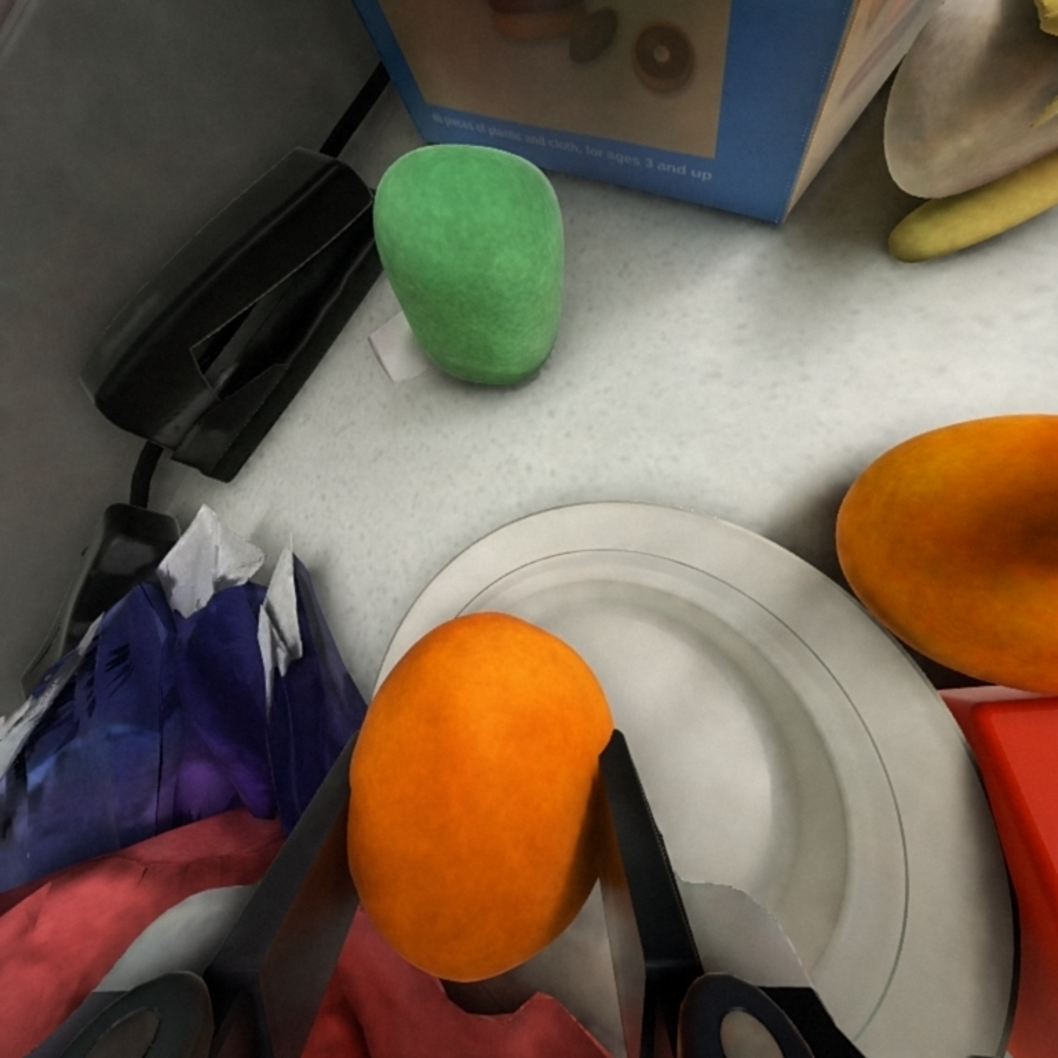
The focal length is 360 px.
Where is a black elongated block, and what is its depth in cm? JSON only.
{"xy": [313, 203], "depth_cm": 15.2}
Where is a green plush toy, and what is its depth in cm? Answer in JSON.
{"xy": [455, 283], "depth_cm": 10.3}
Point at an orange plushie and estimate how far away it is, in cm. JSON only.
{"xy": [464, 739], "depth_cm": 5.9}
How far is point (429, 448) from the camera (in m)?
0.16
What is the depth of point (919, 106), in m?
0.08
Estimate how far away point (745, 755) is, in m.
0.10
